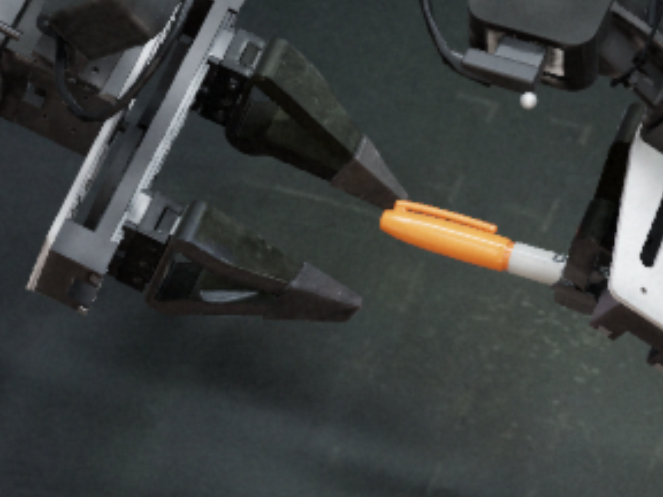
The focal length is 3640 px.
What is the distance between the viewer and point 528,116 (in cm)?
156.6

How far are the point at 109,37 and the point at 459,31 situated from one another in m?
0.322

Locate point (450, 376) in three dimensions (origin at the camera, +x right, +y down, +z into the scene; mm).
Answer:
(48, 52, 1486)

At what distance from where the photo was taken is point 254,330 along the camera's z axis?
1.501m

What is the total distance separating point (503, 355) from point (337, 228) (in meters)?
0.094

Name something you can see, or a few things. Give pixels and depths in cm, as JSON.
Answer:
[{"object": "orange pen cap", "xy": [397, 224], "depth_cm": 138.2}]

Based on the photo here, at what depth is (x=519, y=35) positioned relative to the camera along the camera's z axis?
1233mm

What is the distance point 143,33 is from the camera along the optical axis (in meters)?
1.295

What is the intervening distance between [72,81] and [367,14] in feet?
0.901

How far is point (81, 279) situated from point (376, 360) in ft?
0.618

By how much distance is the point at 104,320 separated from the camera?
4.937 feet

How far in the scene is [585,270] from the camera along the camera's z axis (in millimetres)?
1312

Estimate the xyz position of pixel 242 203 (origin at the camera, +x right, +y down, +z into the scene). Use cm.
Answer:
(-3.8, -1.9, 154.0)

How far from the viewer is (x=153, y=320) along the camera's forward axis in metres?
1.504

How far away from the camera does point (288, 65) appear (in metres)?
1.395
